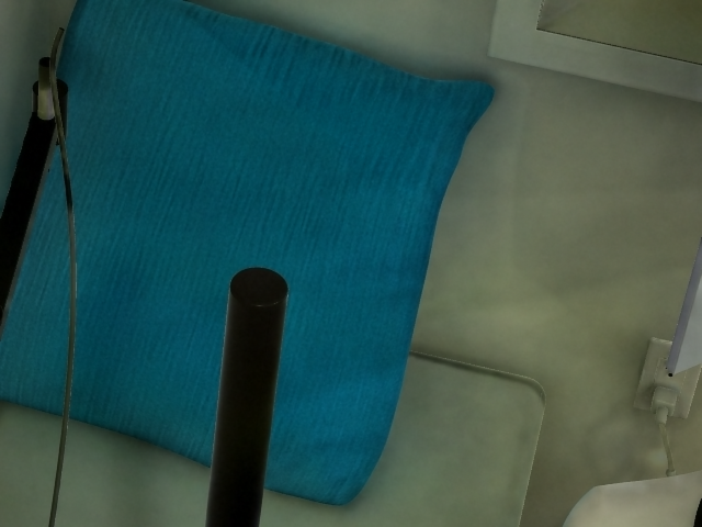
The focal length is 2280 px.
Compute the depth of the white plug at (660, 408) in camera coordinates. 260 centimetres.
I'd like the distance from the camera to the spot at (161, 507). 240 centimetres.
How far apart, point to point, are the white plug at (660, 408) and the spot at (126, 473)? 62 centimetres.
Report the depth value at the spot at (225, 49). 236 centimetres.
